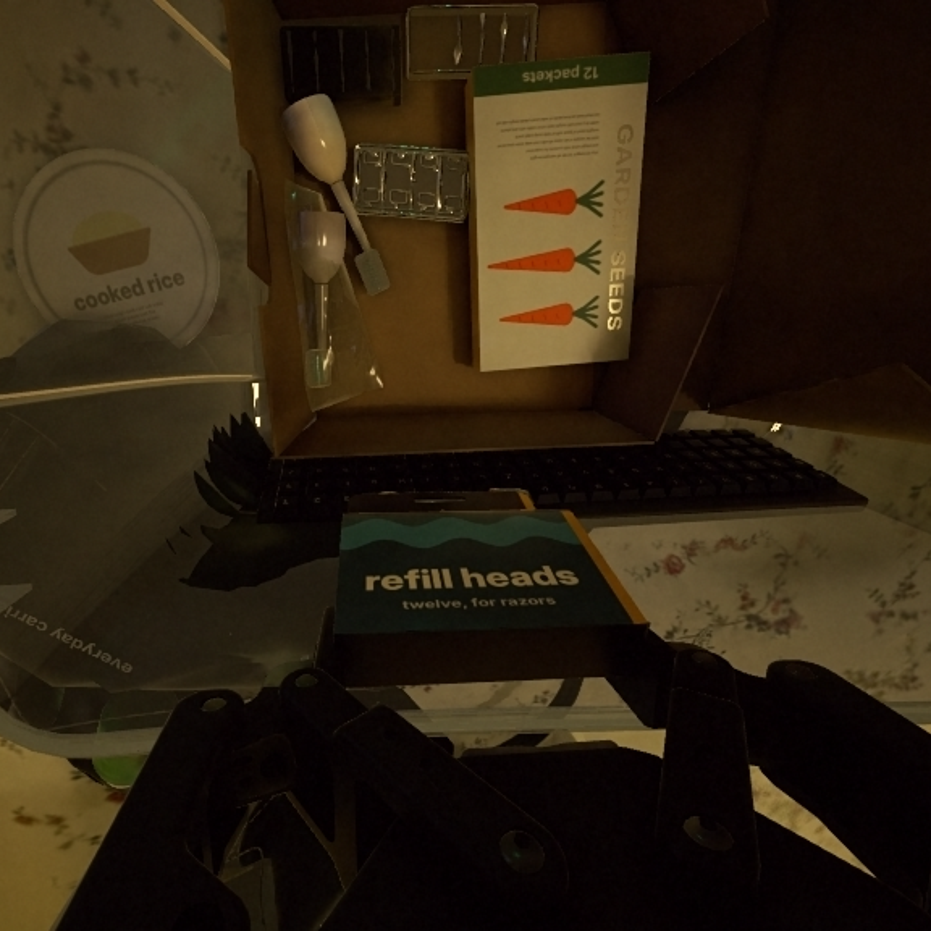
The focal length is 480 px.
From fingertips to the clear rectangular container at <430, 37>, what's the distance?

14.2 inches.

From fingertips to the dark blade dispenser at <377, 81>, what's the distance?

13.4 inches.

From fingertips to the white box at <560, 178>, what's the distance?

11.7 inches.

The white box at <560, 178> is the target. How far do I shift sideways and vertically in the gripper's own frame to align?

Right by 3.9 inches, up by 8.5 inches.

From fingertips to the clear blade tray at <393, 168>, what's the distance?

12.0 inches.

